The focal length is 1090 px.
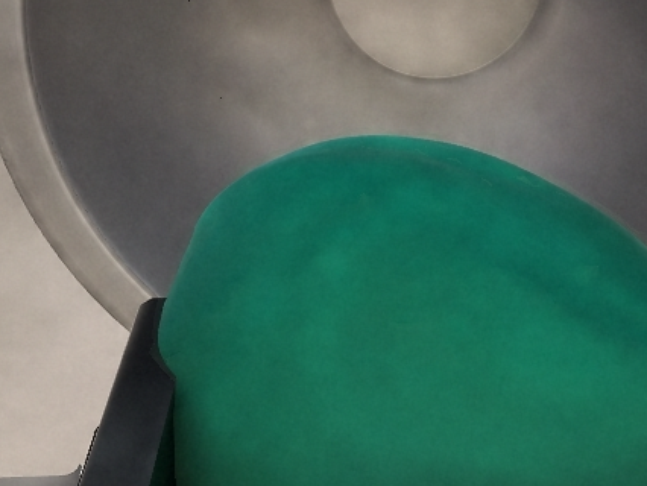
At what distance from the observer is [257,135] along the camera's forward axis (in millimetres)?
253

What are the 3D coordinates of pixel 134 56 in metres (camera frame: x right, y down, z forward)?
(-0.041, -0.040, 0.233)

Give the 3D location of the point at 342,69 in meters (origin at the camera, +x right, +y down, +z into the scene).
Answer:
(0.005, -0.041, 0.257)

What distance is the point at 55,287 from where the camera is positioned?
0.225 m

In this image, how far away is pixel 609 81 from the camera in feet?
0.789

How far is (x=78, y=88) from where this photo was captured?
0.219 meters

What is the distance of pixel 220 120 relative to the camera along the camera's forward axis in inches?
9.79

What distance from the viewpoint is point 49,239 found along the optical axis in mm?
218

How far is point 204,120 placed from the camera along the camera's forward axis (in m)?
0.246

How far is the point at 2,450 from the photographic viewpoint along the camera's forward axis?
246mm

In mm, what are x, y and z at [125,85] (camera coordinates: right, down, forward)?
(-42, -34, 231)

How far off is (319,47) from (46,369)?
0.095 m

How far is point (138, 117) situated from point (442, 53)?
0.073 metres

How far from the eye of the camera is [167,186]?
238 mm

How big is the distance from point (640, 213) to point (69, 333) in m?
0.123
